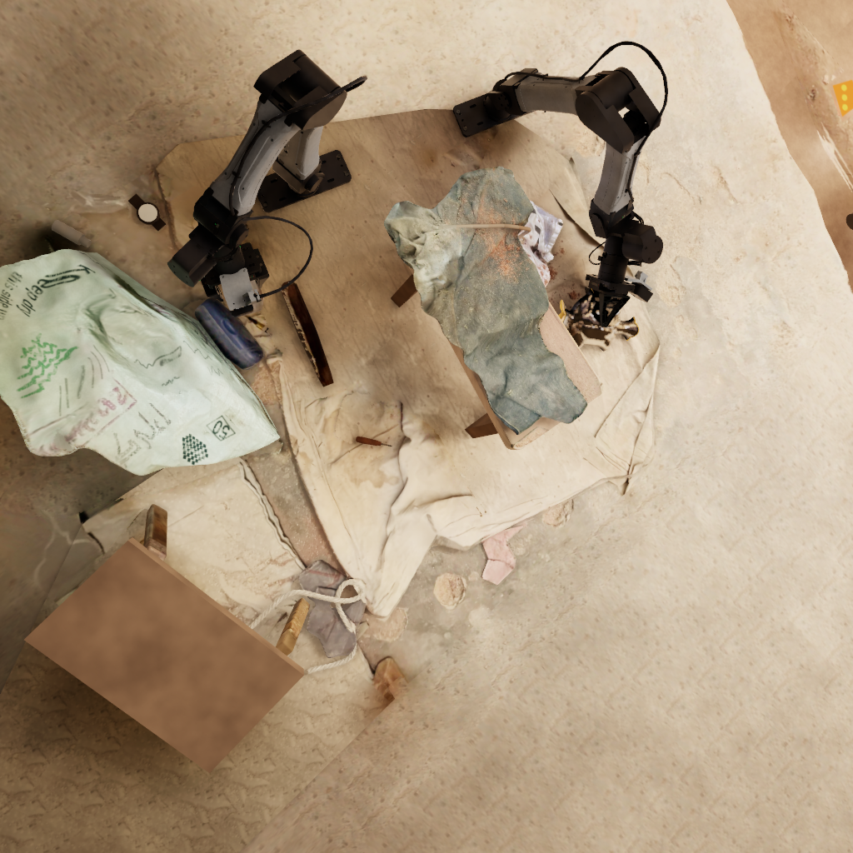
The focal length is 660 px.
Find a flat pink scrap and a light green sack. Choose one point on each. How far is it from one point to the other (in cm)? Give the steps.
Flat pink scrap: pixel (500, 559), depth: about 148.0 cm
Light green sack: pixel (59, 335), depth: about 121.0 cm
Gap across the image: about 96.3 cm
Depth gap = 148.0 - 121.0 = 27.0 cm
Straight-line distance = sqrt(gap across the image^2 + depth gap^2) = sqrt(96.3^2 + 27.0^2) = 100.0 cm
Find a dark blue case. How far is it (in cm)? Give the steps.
Location: (225, 326)
Opposite edges: (203, 301), (254, 365)
Size in pixels = sqrt((254 - 203)^2 + (365 - 301)^2) = 82 px
Real size: about 16.0 cm
Depth = focal length * real size / size in pixels = 660 * 16.0 / 82 = 128.8 cm
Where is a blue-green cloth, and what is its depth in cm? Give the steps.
Location: (453, 264)
Opposite edges: (448, 193), (552, 419)
Size in pixels = sqrt((552 - 448)^2 + (419 - 193)^2) = 249 px
Real size: about 45.0 cm
Depth = focal length * real size / size in pixels = 660 * 45.0 / 249 = 119.3 cm
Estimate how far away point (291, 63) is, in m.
0.976
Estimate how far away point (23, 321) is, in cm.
120.1
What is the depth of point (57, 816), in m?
1.306
